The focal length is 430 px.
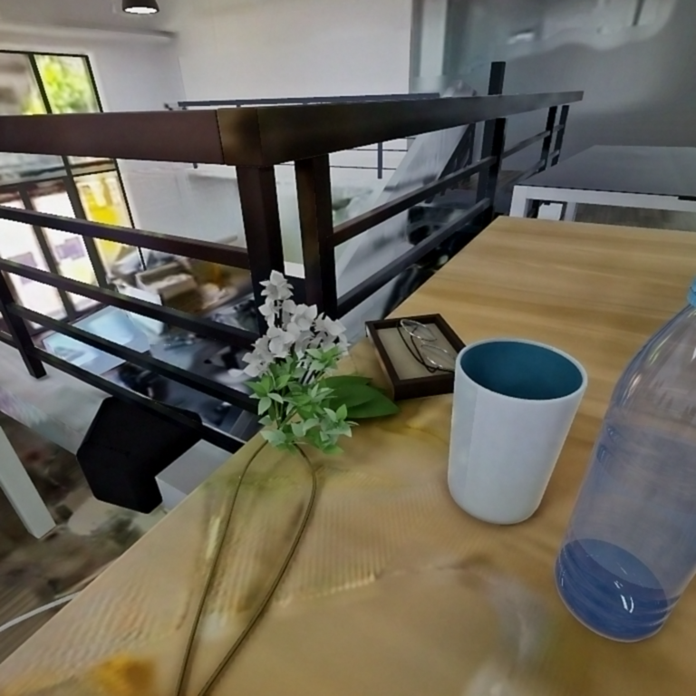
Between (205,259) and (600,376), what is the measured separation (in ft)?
2.27

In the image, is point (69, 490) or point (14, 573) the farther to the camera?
point (69, 490)

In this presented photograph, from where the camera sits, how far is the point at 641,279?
0.71 meters

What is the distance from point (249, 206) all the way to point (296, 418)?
1.413 feet

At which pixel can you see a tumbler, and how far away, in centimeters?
[487, 467], 28.4 centimeters

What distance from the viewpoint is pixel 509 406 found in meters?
0.25

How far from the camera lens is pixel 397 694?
224 millimetres

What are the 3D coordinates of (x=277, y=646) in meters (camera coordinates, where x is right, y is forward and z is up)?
(-0.040, 0.245, -0.171)

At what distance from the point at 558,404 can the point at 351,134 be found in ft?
2.46

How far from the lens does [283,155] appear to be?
2.243 ft

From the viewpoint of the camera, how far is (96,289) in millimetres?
1132

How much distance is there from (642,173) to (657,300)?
57.31 inches

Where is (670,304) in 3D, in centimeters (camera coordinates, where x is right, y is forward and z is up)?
(46.7, 62.0, 6.2)

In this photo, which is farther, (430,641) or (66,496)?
(66,496)

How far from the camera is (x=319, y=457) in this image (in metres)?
0.38

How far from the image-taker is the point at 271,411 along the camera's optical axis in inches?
14.66

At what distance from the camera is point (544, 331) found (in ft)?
1.85

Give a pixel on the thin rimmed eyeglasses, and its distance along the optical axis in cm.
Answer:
(444, 357), 47.0 cm

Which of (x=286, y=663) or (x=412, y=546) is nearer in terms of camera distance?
(x=286, y=663)
